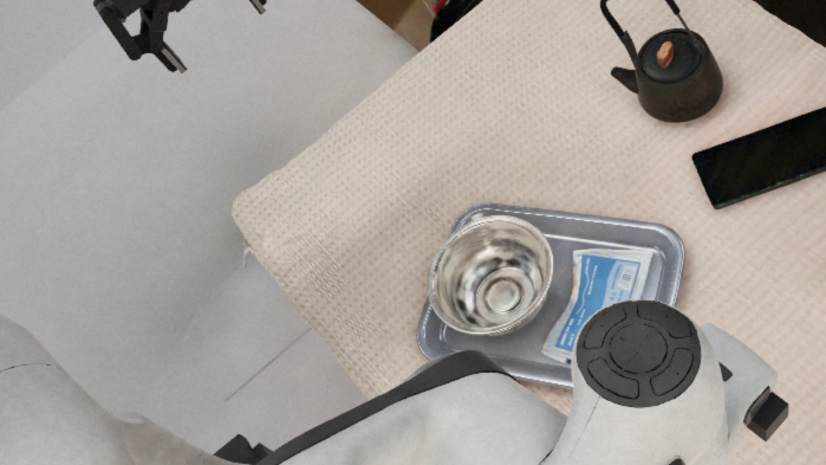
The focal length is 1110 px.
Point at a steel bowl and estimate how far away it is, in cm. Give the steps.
Position in the image: (506, 283)
Edges: (427, 275), (552, 275)
Apparent size = 552 - 427 = 125 px
Real size ~ 13.4 cm
Distance = focal length * real size / apparent size = 1110 * 13.4 / 125 = 119.0 cm
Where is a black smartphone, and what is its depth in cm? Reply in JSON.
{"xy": [722, 166], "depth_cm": 116.8}
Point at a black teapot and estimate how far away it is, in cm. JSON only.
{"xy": [681, 101], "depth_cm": 118.3}
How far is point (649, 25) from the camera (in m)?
1.296
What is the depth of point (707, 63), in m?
1.175
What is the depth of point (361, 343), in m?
1.204
